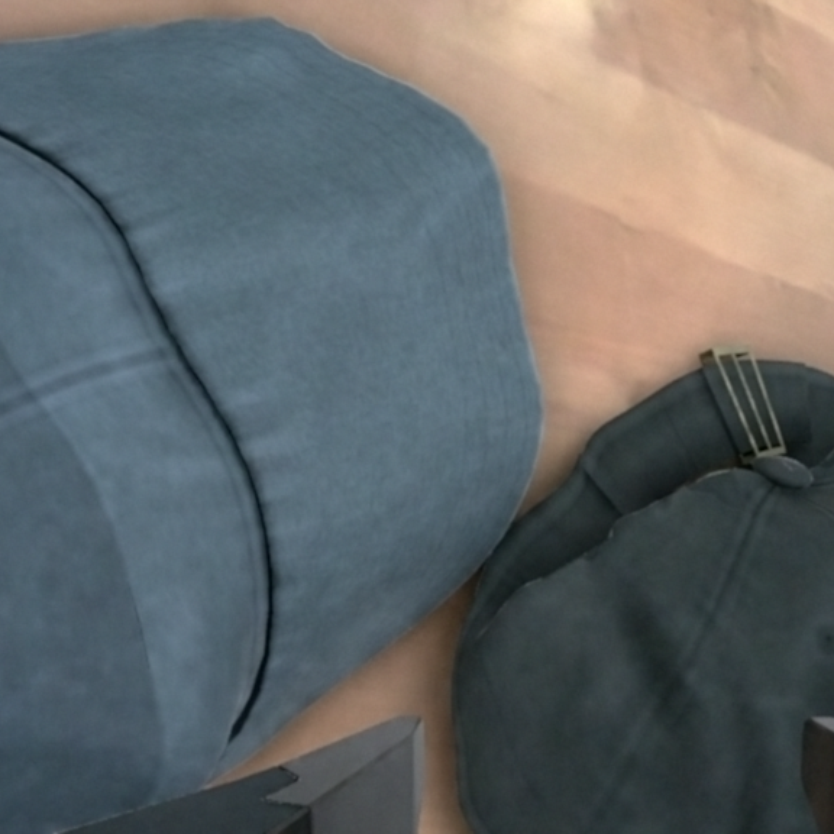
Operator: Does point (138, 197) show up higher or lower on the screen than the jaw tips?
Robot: higher
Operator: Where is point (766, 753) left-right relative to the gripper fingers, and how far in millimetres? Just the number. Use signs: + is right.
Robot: 39
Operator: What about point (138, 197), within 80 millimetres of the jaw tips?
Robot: no
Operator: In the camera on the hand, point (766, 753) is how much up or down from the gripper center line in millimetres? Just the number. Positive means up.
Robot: -35
